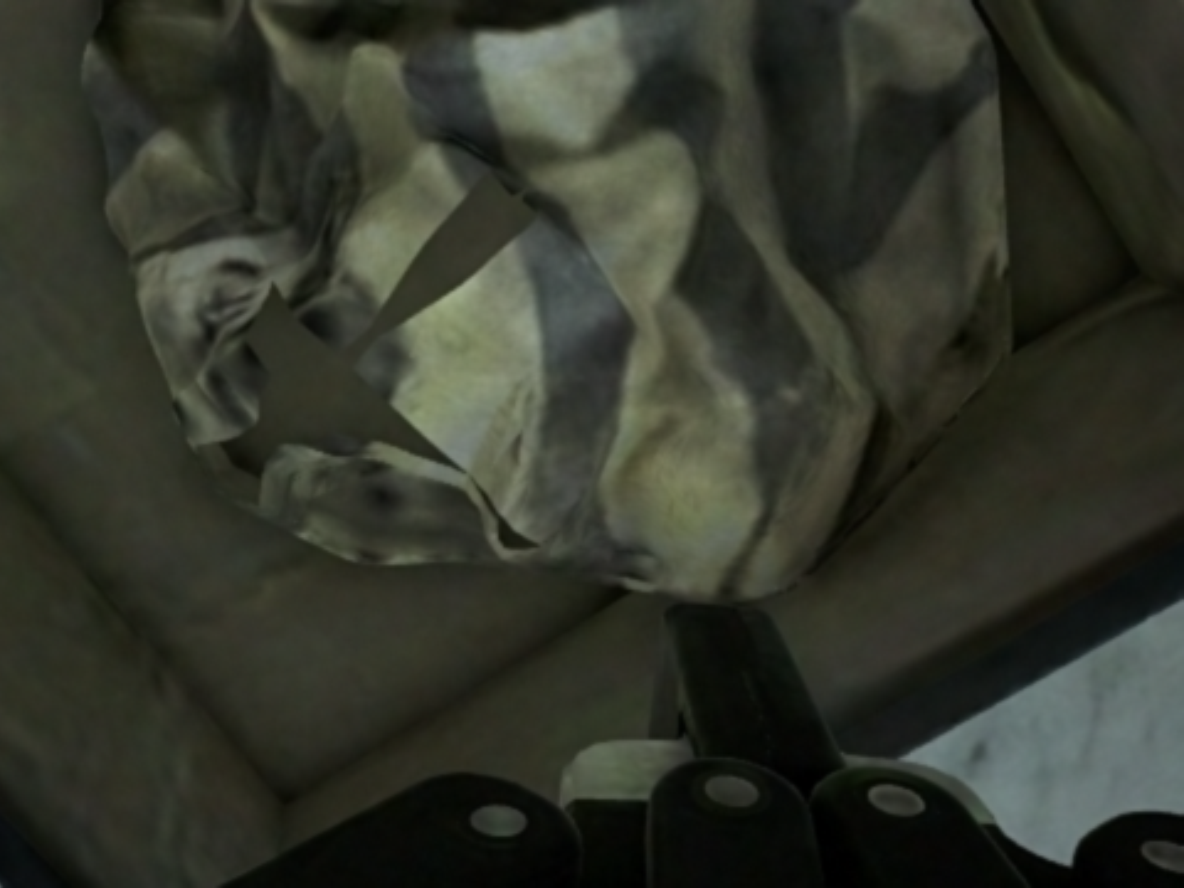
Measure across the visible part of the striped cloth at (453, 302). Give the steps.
True size: about 20.0 cm
Endpoints: (138, 302), (1010, 302)
Apparent size = 1010 - 138 = 872 px
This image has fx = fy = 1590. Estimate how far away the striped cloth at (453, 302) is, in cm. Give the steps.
Distance from the camera = focal length * true size / apparent size = 1590 * 20.0 / 872 = 36.5 cm
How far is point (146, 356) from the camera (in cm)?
40.1
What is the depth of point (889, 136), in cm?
35.7
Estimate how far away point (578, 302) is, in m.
0.31
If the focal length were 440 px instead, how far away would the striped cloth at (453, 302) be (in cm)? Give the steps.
Distance from the camera = focal length * true size / apparent size = 440 * 20.0 / 872 = 10.1 cm
